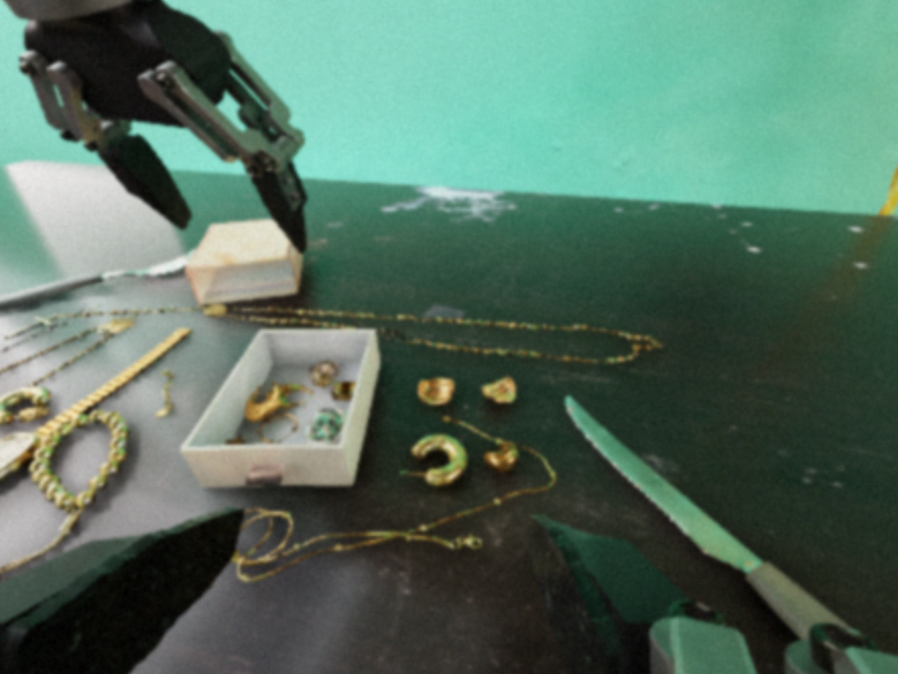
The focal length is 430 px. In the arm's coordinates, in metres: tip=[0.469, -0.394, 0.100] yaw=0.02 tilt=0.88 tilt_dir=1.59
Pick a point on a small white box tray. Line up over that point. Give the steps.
Small white box tray: pixel (283, 465)
Spot straight below the gripper: (401, 605)
Offset right in the picture ≈ -0.051 m
Offset up in the picture ≈ 0.045 m
Picture right, in the arm's axes = (cos(yaw), sin(yaw)) = (cos(0.02), sin(0.02)) = (1.000, 0.020)
Picture up, in the arm's axes = (-sin(yaw), cos(yaw)) = (-0.020, 1.000)
Move = offset right × picture right + offset up × picture up = -0.051 × (1.000, 0.020) + 0.045 × (-0.020, 1.000) = (-0.052, 0.044) m
Goal = tip + move = (0.469, -0.394) + (-0.052, 0.044) = (0.417, -0.350) m
Distance to move = √((-0.052)² + 0.044²) = 0.068 m
Already lined up (within 0.02 m)? 0.068 ≥ 0.02, so no
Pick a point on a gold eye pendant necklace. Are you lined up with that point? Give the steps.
Gold eye pendant necklace: pixel (114, 323)
Spot straight below the gripper: (401, 605)
Offset right in the picture ≈ -0.209 m
Offset up in the picture ≈ 0.173 m
Picture right, in the arm's axes = (cos(yaw), sin(yaw)) = (cos(0.02), sin(0.02)) = (1.000, 0.020)
Picture up, in the arm's axes = (-sin(yaw), cos(yaw)) = (-0.020, 1.000)
Move = offset right × picture right + offset up × picture up = -0.209 × (1.000, 0.020) + 0.173 × (-0.020, 1.000) = (-0.212, 0.169) m
Goal = tip + move = (0.469, -0.394) + (-0.212, 0.169) = (0.257, -0.225) m
Distance to move = √((-0.212)² + 0.169²) = 0.271 m
Lined up (within 0.02 m)? 0.271 ≥ 0.02, so no
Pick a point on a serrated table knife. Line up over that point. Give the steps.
Serrated table knife: pixel (771, 583)
Spot straight below the gripper: (401, 605)
Offset right in the picture ≈ 0.123 m
Offset up in the picture ≈ 0.003 m
Picture right, in the arm's axes = (cos(yaw), sin(yaw)) = (cos(0.02), sin(0.02)) = (1.000, 0.020)
Picture up, in the arm's axes = (-sin(yaw), cos(yaw)) = (-0.020, 1.000)
Move = offset right × picture right + offset up × picture up = 0.123 × (1.000, 0.020) + 0.003 × (-0.020, 1.000) = (0.123, 0.005) m
Goal = tip + move = (0.469, -0.394) + (0.123, 0.005) = (0.592, -0.389) m
Distance to move = √(0.123² + 0.005²) = 0.123 m
Already lined up (within 0.02 m)? 0.123 ≥ 0.02, so no
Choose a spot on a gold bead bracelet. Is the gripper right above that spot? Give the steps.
Gold bead bracelet: pixel (37, 467)
Spot straight below the gripper: (401, 605)
Offset right in the picture ≈ -0.162 m
Offset up in the picture ≈ 0.052 m
Picture right, in the arm's axes = (cos(yaw), sin(yaw)) = (cos(0.02), sin(0.02)) = (1.000, 0.020)
Picture up, in the arm's axes = (-sin(yaw), cos(yaw)) = (-0.020, 1.000)
Move = offset right × picture right + offset up × picture up = -0.162 × (1.000, 0.020) + 0.052 × (-0.020, 1.000) = (-0.163, 0.049) m
Goal = tip + move = (0.469, -0.394) + (-0.163, 0.049) = (0.306, -0.345) m
Distance to move = √((-0.163)² + 0.049²) = 0.170 m
Lined up (within 0.02 m)? 0.170 ≥ 0.02, so no
